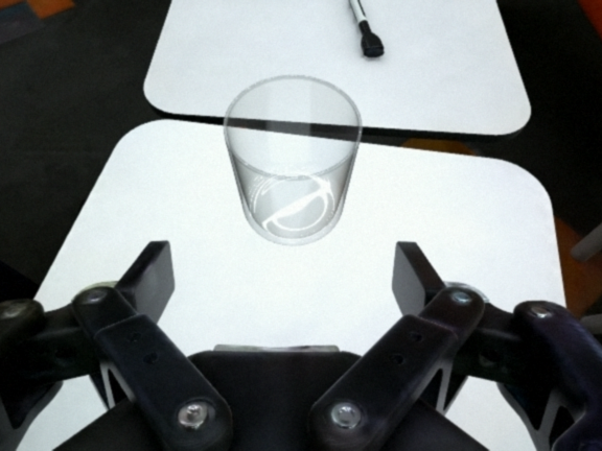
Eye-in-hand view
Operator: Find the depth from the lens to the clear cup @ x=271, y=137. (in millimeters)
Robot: The depth is 294 mm.
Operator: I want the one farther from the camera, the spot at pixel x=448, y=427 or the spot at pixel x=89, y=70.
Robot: That's the spot at pixel x=89, y=70.
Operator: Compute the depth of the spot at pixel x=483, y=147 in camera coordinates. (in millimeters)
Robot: 1165 mm from the camera.
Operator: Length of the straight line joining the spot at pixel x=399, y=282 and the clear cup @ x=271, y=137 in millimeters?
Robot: They're about 180 mm apart.
